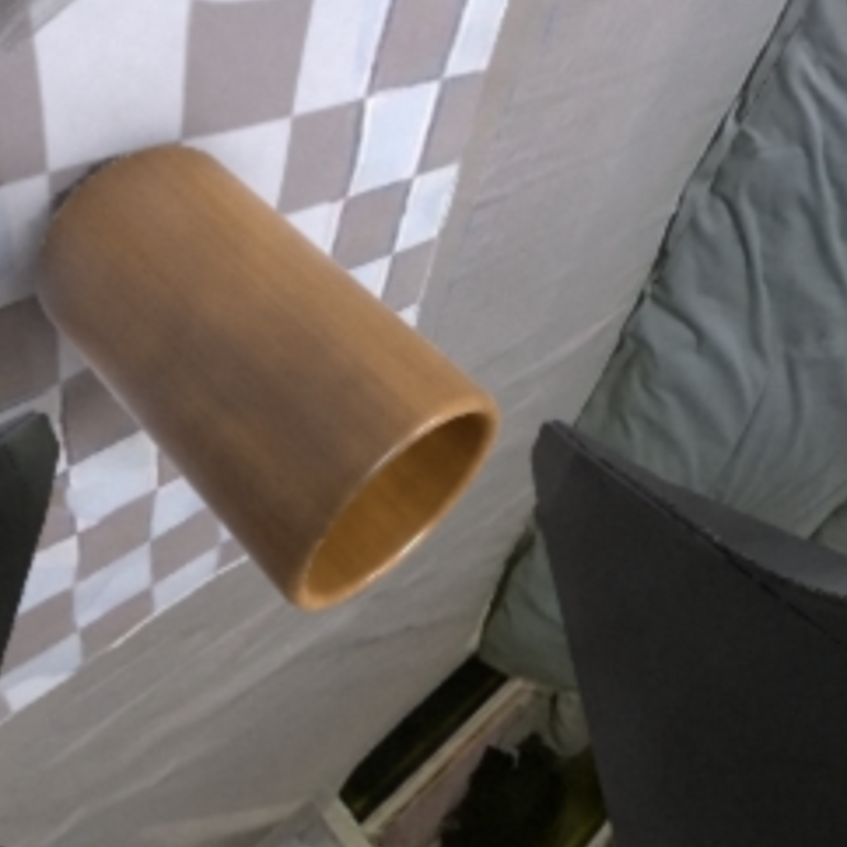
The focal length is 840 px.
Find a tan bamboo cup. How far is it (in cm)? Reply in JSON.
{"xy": [288, 463], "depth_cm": 18.4}
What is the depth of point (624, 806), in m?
0.112
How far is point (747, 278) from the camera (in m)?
0.890
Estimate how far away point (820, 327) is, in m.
0.931
